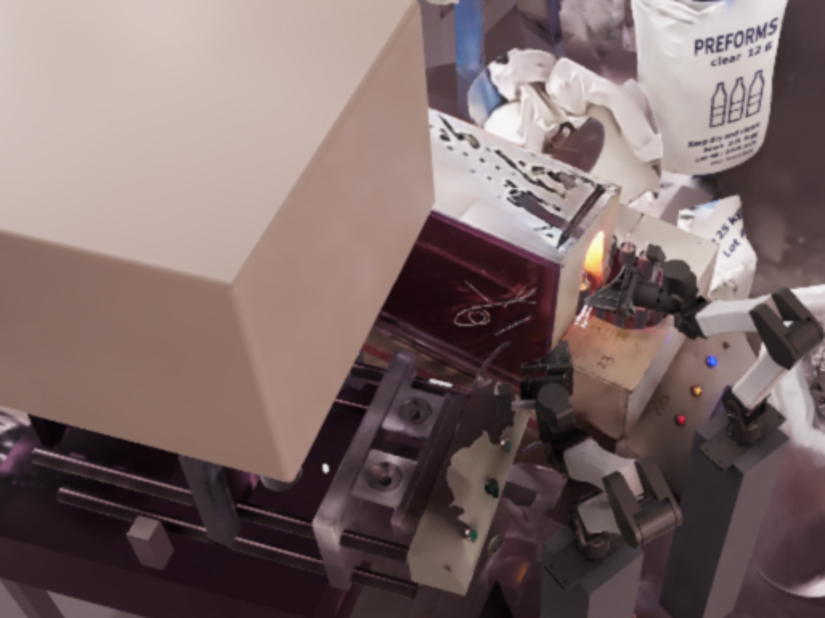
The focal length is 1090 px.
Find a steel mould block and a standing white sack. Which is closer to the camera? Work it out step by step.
Steel mould block: pixel (379, 477), depth ≈ 210.0 cm
Standing white sack: pixel (715, 79), depth ≈ 357.1 cm
Comparison: 210.0 < 357.1
Closer to the camera: steel mould block
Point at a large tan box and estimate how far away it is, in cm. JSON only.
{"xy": [220, 230], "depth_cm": 139.5}
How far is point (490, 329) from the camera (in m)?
2.673
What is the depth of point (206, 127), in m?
1.528
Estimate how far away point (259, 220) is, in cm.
140.7
